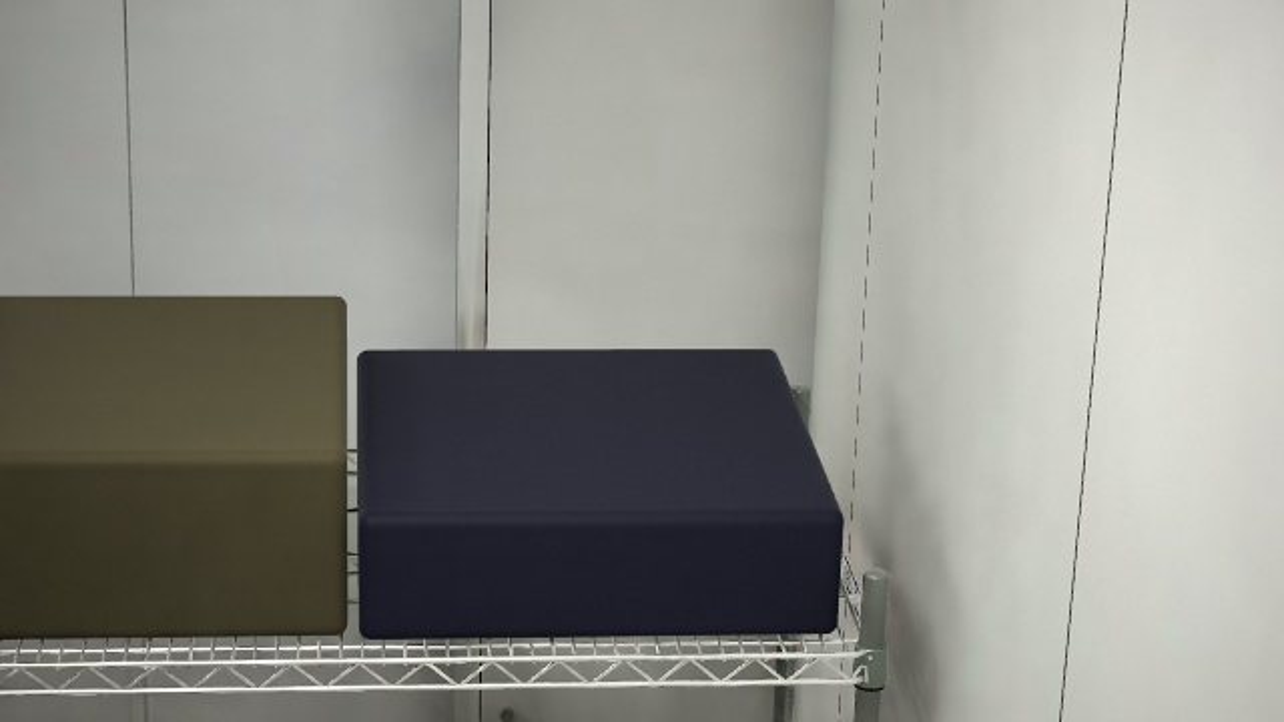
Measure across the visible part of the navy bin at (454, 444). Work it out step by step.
True size ≈ 45.6 cm
Opposite edges: (357, 494), (834, 494)
Apparent size = 834 − 357 = 477 px
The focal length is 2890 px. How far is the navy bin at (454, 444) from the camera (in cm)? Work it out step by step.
Distance from the camera = focal length × true size / apparent size = 2890 × 45.6 / 477 = 276.3 cm
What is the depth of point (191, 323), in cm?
300.3
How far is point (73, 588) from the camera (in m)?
2.699
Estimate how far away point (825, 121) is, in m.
3.697
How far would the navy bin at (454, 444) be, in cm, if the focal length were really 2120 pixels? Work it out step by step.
Distance from the camera = focal length × true size / apparent size = 2120 × 45.6 / 477 = 202.7 cm
